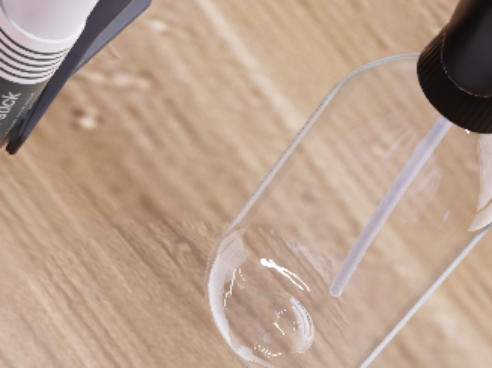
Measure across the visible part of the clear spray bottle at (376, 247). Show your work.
Actual size: about 5.9 cm
Endpoints: (277, 159), (430, 295)
Apparent size = sqrt((430 - 277)^2 + (295 - 159)^2) = 205 px
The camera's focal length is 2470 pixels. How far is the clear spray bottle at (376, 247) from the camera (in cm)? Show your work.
Distance from the camera = focal length * actual size / apparent size = 2470 * 5.9 / 205 = 71.1 cm
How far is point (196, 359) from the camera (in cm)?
75.7
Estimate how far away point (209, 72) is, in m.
0.834
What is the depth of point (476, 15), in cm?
64.0
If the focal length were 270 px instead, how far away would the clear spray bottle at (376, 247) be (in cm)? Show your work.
Distance from the camera = focal length * actual size / apparent size = 270 * 5.9 / 205 = 7.8 cm
